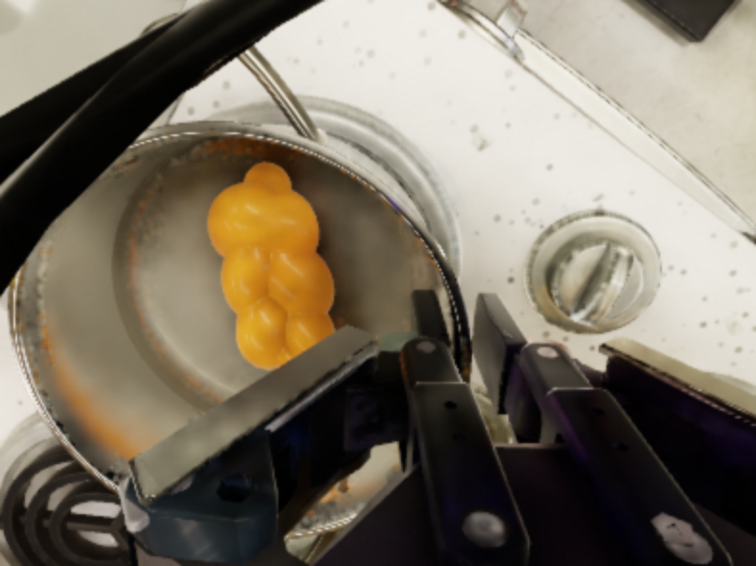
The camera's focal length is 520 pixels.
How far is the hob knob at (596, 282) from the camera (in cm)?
19.6
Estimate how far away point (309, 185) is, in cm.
19.0
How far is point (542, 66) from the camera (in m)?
0.315
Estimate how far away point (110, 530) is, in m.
0.254
